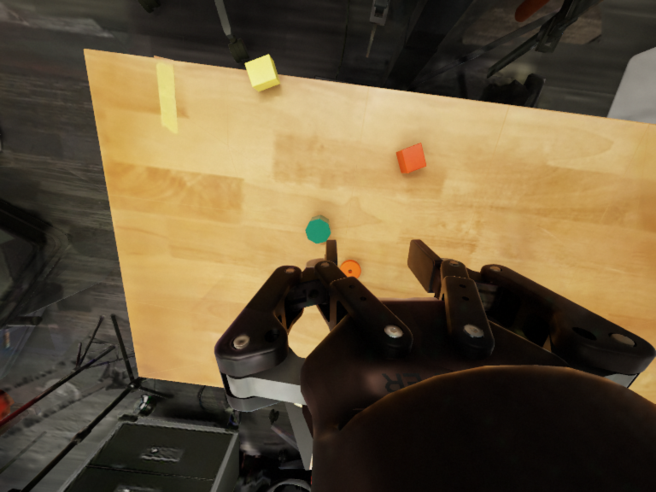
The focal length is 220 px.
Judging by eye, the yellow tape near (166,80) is 32.4 centimetres from the camera.
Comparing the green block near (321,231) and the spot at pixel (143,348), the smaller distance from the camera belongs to the green block near (321,231).
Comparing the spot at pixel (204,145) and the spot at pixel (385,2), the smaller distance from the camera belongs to the spot at pixel (385,2).
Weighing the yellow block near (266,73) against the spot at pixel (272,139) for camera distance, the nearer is the yellow block near (266,73).
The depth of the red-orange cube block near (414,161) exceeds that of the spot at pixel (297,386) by 24.6 centimetres.
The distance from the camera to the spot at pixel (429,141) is 33.6 centimetres.
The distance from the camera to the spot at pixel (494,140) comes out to 33.3 centimetres.
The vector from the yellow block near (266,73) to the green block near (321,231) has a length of 22.1 centimetres.
